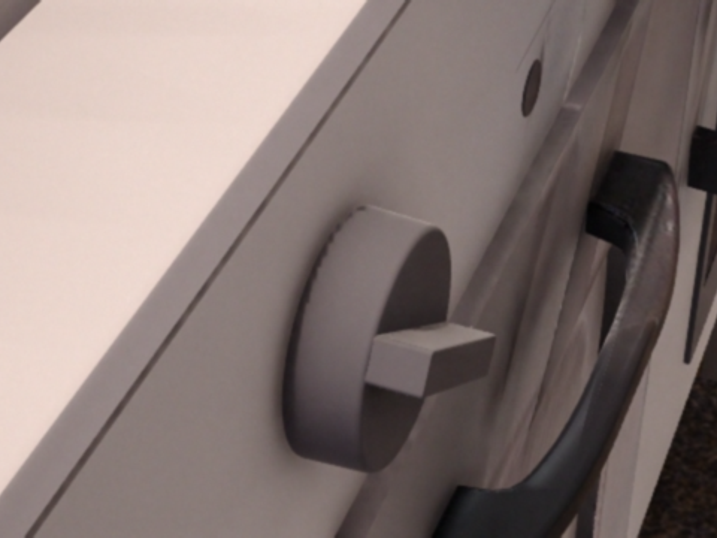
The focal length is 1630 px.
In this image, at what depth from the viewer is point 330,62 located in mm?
220

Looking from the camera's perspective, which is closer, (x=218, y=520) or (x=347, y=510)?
(x=218, y=520)

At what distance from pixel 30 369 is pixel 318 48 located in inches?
2.62

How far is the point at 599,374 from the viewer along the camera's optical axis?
347mm

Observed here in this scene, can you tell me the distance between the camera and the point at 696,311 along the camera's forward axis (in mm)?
691

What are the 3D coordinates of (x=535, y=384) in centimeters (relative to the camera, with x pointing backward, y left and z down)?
(-38.1, -4.1, 2.7)

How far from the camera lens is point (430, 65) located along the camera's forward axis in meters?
0.261

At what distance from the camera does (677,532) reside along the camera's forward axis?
862mm

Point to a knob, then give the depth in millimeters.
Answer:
[395,319], 232 millimeters

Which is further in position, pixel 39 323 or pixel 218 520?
pixel 218 520

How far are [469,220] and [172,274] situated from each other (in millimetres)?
127

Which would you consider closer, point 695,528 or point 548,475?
point 548,475

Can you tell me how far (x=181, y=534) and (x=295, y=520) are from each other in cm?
4.5

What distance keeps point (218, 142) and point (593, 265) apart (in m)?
0.226

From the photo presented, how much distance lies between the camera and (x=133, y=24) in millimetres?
225

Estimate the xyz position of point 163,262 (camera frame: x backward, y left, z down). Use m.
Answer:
(-0.188, 0.022, -0.001)

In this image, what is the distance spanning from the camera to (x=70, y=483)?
17.6 centimetres

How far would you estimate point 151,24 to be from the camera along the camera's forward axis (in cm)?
22.5
